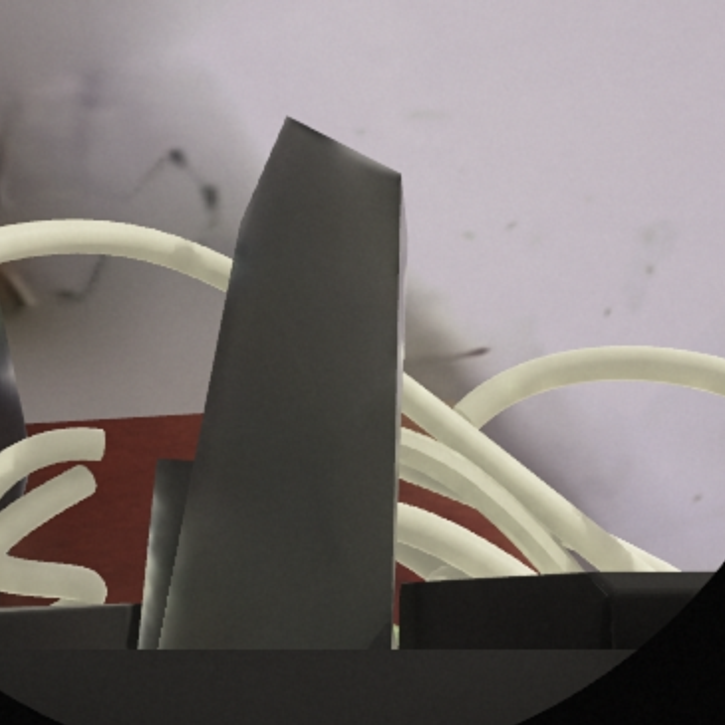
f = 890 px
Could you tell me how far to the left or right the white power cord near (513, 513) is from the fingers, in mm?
46 mm right, more or less.
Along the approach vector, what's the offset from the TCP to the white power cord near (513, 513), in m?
Roughly 0.042 m.
